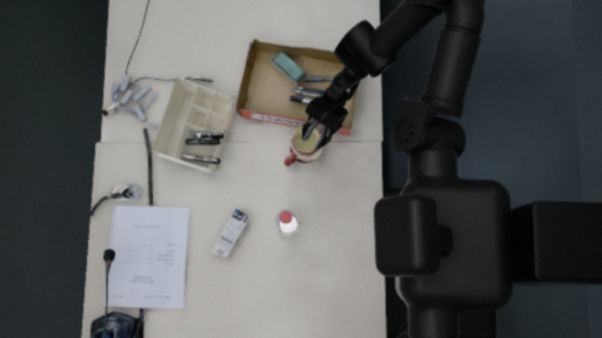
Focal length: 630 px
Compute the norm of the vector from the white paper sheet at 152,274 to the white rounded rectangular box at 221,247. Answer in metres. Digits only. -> 0.21
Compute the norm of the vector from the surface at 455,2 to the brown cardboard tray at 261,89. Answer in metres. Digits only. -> 0.75
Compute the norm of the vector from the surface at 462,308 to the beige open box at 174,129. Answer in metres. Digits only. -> 1.01
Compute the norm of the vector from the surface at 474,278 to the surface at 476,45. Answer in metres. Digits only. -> 0.46
